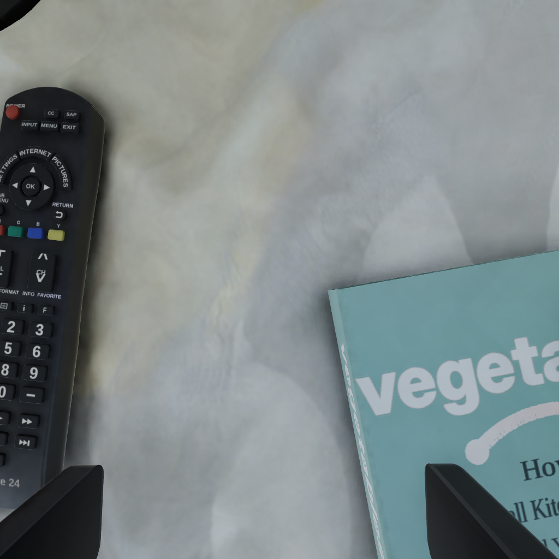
The spot at (x=186, y=158), relative to the gripper: left side or right side?

Left

Along the gripper's pointing direction, how far is the fingertip plane from the spot at (x=141, y=501)?

5.0 cm

Say whether the spot at (x=294, y=523) is left of the gripper. Write 1 for yes and 0 for no.

0

